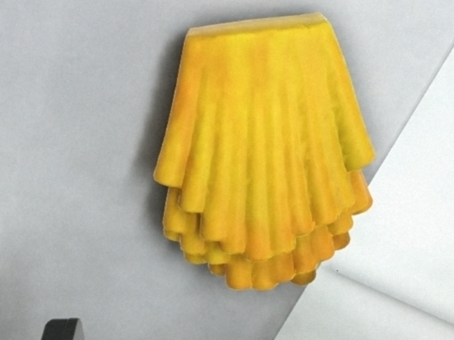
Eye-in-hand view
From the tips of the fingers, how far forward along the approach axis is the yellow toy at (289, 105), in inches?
1.5 in
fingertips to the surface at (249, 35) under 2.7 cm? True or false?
False
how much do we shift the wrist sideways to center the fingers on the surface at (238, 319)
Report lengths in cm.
Left 1.1 cm
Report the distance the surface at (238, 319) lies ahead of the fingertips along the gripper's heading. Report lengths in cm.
4.4 cm
